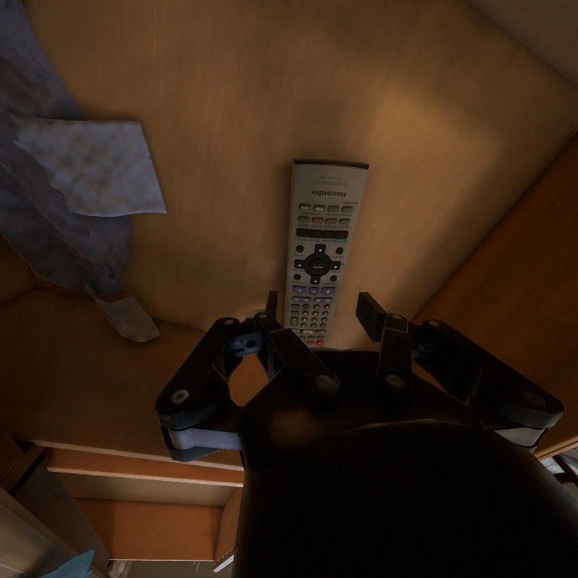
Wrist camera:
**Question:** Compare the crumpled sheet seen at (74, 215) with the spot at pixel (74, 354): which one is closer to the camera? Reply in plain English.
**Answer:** It looks like the crumpled sheet seen at (74, 215) is nearer.

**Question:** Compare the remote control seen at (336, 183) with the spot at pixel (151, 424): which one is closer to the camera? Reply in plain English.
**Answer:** It looks like the remote control seen at (336, 183) is nearer.

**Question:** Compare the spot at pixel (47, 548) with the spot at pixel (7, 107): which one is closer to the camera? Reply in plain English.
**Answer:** It looks like the spot at pixel (7, 107) is nearer.

